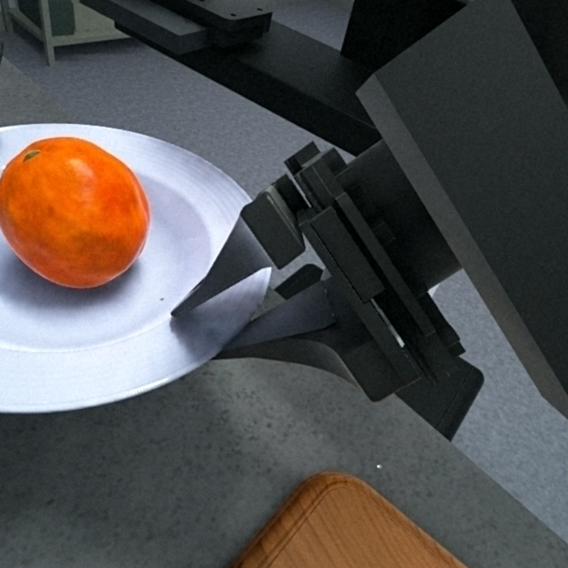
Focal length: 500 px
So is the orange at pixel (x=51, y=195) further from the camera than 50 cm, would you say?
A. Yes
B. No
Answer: B
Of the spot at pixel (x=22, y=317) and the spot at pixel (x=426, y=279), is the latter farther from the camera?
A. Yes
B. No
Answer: B
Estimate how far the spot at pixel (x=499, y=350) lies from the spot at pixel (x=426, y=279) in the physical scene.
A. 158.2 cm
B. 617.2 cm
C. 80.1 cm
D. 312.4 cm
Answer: A
